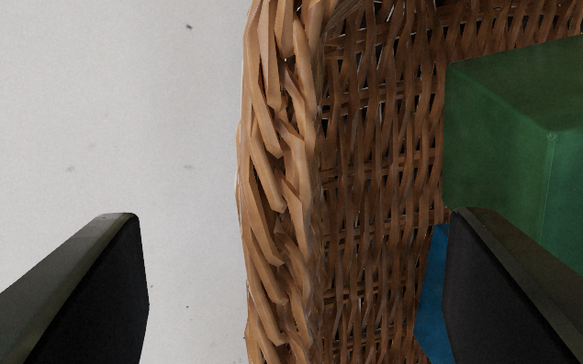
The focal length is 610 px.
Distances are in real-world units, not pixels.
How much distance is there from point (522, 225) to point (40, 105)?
0.13 meters

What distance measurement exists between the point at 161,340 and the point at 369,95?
116 millimetres

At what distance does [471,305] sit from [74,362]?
52 millimetres

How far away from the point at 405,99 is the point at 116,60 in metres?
0.08

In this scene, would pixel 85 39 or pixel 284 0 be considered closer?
pixel 284 0

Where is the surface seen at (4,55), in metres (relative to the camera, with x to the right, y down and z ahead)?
(-0.075, -0.033, 0.161)

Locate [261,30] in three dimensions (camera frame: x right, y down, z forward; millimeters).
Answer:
(-5, -27, 111)

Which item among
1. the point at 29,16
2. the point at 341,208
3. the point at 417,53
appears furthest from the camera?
the point at 341,208

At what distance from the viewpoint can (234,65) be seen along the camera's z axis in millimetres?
179

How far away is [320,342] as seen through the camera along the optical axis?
21.0cm

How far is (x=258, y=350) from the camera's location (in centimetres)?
14.9

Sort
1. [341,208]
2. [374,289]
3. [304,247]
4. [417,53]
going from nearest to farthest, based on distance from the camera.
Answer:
[304,247], [417,53], [341,208], [374,289]

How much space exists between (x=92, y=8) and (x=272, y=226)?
0.257ft

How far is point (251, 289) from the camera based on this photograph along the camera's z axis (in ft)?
0.45

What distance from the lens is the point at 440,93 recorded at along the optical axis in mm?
187

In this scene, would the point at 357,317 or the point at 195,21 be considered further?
the point at 357,317

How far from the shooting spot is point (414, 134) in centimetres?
19.3

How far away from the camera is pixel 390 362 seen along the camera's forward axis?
244 millimetres

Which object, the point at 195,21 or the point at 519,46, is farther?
the point at 519,46

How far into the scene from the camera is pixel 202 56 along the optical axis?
175 mm

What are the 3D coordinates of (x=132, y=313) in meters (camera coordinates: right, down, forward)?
(-0.024, 0.020, 0.093)

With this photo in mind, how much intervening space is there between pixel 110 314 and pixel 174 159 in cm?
11.0

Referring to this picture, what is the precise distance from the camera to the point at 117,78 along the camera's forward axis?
0.564 ft
